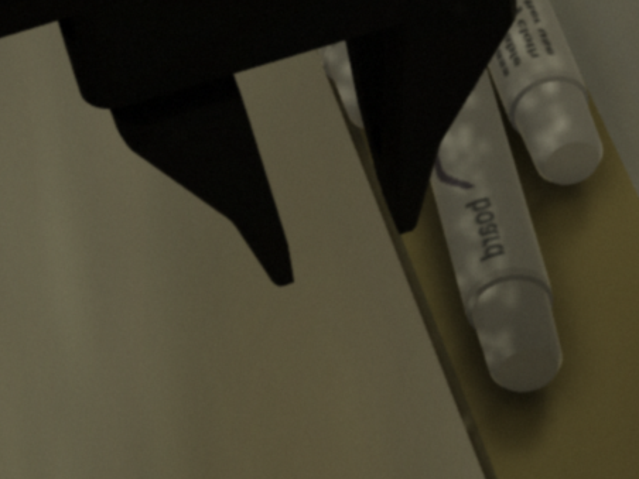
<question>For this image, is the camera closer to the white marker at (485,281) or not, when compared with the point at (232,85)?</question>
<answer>no</answer>
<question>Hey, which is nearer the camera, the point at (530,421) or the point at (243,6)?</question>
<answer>point at (243,6)</answer>
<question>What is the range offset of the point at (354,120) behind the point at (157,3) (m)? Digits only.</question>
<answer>0.189</answer>
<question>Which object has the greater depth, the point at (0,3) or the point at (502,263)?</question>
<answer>point at (502,263)</answer>
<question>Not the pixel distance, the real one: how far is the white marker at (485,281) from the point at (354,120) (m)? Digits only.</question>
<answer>0.062</answer>
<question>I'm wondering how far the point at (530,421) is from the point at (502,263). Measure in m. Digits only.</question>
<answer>0.032</answer>
